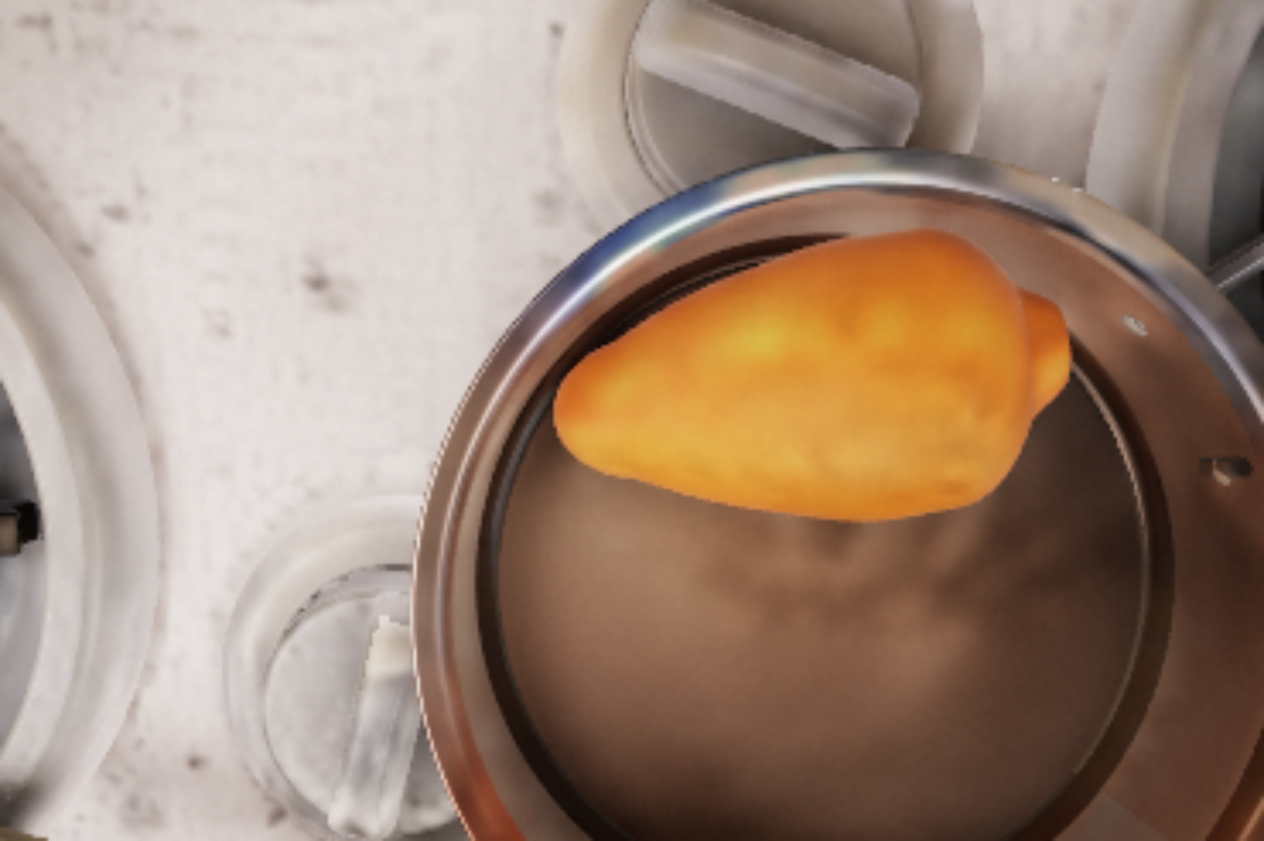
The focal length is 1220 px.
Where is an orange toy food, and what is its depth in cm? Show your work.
Location: (807, 394)
Edge pixels: (553, 423), (1068, 350)
Size in the image = √((1068 − 553)² + (423 − 350)²) = 520 px
True size ≈ 5.6 cm
Distance = focal length × true size / size in the image = 1220 × 5.6 / 520 = 13.1 cm
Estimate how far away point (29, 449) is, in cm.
16.1
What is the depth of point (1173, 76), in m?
0.14
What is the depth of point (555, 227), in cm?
16.3
